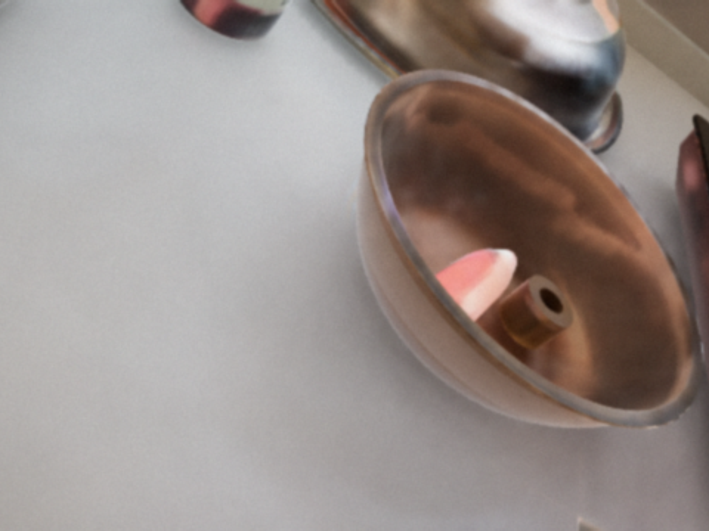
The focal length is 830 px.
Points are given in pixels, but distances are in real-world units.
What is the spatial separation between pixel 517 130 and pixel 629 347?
0.134 m

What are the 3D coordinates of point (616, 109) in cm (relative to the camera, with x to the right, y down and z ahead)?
(21.7, -12.9, 68.2)

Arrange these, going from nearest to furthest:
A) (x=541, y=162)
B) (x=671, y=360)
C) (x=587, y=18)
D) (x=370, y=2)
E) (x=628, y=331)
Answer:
(x=671, y=360) → (x=628, y=331) → (x=541, y=162) → (x=370, y=2) → (x=587, y=18)

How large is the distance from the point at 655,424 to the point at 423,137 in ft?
0.623

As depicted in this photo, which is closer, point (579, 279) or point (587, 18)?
point (579, 279)

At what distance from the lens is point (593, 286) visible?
0.466m

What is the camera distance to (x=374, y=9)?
0.528 m

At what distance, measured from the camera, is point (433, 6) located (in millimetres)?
523

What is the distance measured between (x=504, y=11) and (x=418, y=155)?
0.491 ft

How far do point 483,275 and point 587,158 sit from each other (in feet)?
0.382

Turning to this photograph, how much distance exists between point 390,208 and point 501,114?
15.5 centimetres

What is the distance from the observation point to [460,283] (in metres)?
0.382

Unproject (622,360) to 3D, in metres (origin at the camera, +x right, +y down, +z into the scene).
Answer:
(0.140, 0.050, 0.431)

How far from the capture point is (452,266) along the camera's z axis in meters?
0.399

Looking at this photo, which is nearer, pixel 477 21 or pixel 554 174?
pixel 554 174

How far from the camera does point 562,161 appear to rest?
0.472 m

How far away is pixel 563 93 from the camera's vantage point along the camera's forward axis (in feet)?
1.866

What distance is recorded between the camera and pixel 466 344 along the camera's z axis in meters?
0.327

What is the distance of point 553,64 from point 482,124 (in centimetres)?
12.6

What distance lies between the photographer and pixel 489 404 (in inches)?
14.17

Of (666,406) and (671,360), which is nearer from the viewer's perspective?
(666,406)

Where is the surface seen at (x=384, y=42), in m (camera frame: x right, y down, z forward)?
(0.020, -0.143, 0.534)

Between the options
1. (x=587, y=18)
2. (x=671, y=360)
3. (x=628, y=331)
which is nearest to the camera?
(x=671, y=360)
